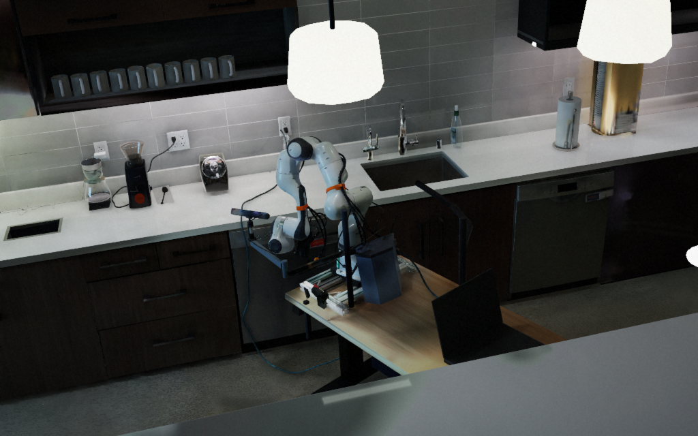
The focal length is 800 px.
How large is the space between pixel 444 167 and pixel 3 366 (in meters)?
2.696

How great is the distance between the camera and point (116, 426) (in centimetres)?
403.4

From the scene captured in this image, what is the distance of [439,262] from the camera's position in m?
4.564

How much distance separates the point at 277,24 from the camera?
4.321 meters

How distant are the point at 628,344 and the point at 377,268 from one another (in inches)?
43.27

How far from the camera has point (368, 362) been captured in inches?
166.12

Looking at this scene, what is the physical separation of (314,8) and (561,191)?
171.7 centimetres

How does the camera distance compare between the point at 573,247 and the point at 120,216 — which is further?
the point at 573,247

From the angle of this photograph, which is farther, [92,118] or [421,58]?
[421,58]

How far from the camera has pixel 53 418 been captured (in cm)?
411.5

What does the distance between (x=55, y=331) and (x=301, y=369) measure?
1304mm

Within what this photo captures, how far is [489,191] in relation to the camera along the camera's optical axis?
4.441 meters

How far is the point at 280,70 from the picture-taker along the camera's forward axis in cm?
420.1

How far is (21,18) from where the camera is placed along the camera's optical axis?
3671 mm

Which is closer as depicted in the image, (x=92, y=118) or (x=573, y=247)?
(x=92, y=118)

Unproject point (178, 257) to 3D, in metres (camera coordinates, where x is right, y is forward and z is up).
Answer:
(-0.881, 4.115, -0.202)

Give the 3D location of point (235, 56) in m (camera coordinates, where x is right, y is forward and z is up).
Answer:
(-0.617, 4.336, 0.880)
